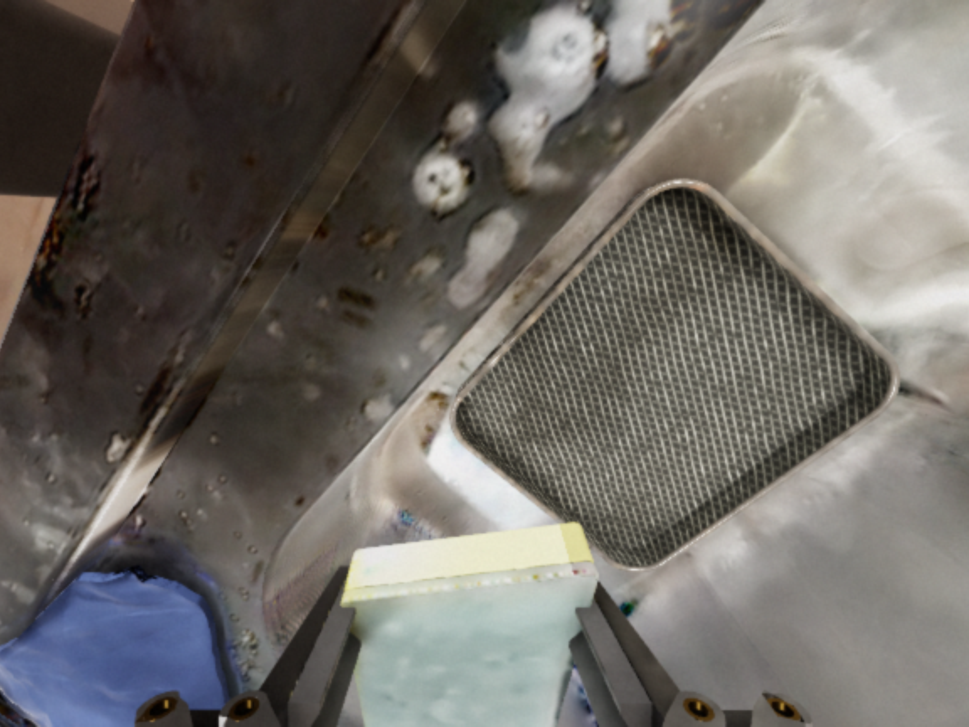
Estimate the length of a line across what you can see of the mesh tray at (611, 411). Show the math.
Physical span ≈ 23.1 cm
Edges: (553, 284), (772, 489)
Span in the image = √((772 - 553)² + (489 - 284)²) = 300 px
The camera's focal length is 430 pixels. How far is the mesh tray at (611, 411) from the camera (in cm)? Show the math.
Distance = focal length × physical span / span in the image = 430 × 23.1 / 300 = 33.1 cm
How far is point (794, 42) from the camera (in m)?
0.219
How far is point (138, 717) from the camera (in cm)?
9.1
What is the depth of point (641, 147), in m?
0.275
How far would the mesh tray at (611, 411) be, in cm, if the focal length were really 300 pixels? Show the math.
Distance = focal length × physical span / span in the image = 300 × 23.1 / 300 = 23.1 cm
